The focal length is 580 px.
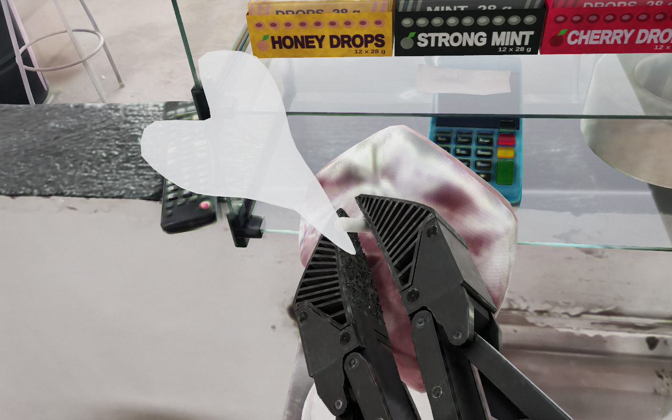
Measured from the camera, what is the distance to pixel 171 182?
0.512m

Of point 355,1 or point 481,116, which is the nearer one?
point 481,116

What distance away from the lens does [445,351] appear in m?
0.194

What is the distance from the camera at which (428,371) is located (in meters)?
0.189

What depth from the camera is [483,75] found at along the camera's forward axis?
391 mm

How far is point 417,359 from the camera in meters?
0.194

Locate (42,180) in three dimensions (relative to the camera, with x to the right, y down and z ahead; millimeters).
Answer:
(-280, -28, 556)

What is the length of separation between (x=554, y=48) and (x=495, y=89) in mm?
62

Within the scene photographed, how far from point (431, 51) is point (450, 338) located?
0.276 m

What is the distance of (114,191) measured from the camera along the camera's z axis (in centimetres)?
53.3

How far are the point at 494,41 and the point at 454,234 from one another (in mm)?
225

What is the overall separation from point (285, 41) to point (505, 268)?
240mm

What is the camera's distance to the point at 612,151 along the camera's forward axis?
474 mm

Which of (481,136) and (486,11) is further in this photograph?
(481,136)

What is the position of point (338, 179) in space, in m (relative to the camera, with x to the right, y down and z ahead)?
(0.002, -0.017, 0.316)

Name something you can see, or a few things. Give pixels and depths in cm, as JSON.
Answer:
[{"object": "small paper slip", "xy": [450, 80], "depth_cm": 39.2}]

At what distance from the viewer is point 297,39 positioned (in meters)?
0.422

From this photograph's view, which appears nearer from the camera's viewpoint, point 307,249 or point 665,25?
point 307,249
